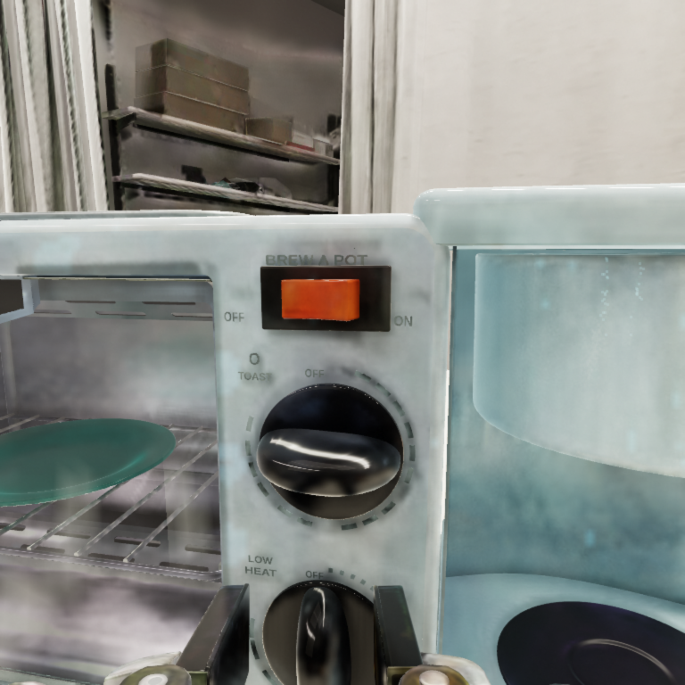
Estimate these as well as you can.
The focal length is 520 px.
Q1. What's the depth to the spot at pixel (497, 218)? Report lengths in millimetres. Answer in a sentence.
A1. From where the picture was taken, the spot at pixel (497, 218) is about 114 mm away.

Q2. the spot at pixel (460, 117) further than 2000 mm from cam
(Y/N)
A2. N

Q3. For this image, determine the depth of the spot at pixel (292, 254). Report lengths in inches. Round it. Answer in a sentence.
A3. In this image, the depth of the spot at pixel (292, 254) is roughly 5 in.

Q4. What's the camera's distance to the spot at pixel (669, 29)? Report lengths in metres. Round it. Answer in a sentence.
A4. Measured from the camera, the spot at pixel (669, 29) is 0.87 m away.

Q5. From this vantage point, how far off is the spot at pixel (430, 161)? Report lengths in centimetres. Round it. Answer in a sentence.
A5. The camera is separated from the spot at pixel (430, 161) by 121 cm.

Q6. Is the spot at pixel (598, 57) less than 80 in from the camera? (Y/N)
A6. Y

